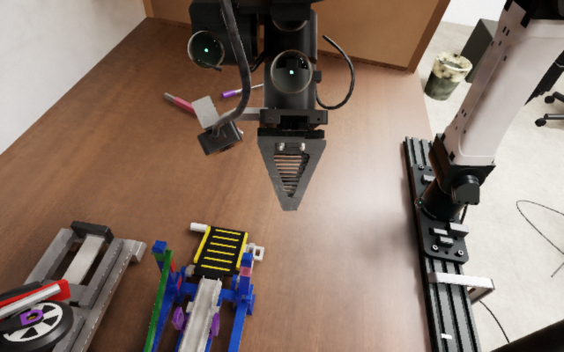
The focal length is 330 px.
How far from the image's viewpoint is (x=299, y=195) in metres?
0.33

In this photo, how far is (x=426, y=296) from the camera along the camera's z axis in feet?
1.58

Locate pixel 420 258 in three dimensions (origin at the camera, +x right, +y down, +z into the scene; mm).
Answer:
(223, 133, 524)

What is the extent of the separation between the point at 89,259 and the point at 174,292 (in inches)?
5.02

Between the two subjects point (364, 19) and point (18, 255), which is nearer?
point (18, 255)

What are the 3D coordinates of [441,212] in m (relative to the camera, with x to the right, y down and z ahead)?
(0.261, 0.060, 0.532)

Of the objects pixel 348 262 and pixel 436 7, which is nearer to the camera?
pixel 348 262

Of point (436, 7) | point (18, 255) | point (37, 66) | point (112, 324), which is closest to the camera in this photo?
point (112, 324)

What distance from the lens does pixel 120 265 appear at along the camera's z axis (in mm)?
442

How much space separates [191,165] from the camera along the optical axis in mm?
610

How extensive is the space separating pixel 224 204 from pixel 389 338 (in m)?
0.32

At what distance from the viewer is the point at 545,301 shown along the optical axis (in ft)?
4.32

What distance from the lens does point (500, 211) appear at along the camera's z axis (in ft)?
5.28

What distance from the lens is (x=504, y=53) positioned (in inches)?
13.57

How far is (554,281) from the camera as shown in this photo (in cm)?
138.3

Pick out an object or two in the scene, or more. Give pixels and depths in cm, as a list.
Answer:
- bracket [178, 317]: 37.6 cm
- ramp [223, 247]: 49.1 cm
- post [244, 264]: 35.5 cm
- brace [152, 330]: 34.7 cm
- channel [209, 289]: 43.1 cm

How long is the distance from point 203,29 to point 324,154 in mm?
396

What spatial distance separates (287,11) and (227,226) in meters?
0.35
